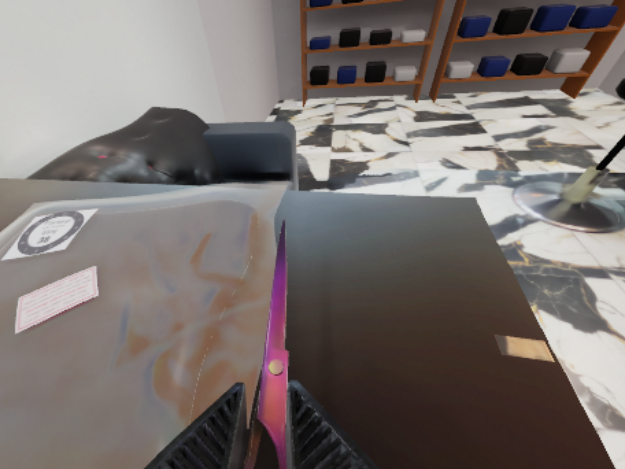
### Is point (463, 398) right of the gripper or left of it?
right

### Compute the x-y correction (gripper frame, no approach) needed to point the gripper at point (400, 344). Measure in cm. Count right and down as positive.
(7.7, 1.8)

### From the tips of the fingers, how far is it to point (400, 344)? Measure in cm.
10.0

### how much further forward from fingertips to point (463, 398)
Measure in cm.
3.4

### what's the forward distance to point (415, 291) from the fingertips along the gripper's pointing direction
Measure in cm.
9.4

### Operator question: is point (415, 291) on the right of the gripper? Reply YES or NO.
YES

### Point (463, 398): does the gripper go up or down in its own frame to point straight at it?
down

